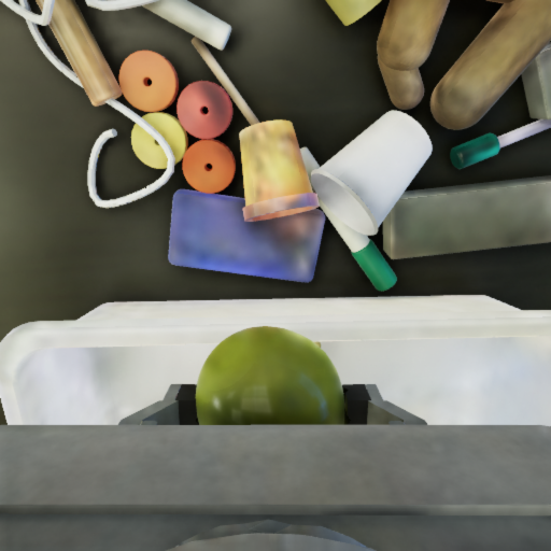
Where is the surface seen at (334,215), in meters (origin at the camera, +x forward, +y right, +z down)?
(0.317, 0.041, -0.042)

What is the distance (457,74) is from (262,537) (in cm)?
28.7

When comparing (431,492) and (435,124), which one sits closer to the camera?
(431,492)

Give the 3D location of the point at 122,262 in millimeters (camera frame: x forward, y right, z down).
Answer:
(339, -116, -10)

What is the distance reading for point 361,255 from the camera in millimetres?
327

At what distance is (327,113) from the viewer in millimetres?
307

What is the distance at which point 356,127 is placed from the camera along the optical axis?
311mm

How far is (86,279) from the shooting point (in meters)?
0.343

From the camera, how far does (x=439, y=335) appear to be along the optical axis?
0.854 ft

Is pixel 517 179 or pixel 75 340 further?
pixel 517 179

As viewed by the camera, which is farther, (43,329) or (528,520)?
(43,329)

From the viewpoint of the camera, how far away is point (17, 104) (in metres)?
0.296

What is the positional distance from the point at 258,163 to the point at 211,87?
0.206 feet

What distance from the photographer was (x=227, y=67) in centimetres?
29.4

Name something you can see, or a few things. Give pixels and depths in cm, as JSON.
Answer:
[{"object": "light brown peg", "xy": [83, 44], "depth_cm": 26.8}, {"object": "white cup", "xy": [391, 149], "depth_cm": 26.9}, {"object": "orange disc", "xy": [212, 153], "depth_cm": 30.2}, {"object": "yellow-orange tapered container", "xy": [283, 178], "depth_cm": 26.8}]

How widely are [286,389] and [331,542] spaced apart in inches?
3.64

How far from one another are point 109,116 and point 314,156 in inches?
5.59

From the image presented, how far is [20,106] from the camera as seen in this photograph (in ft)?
0.973
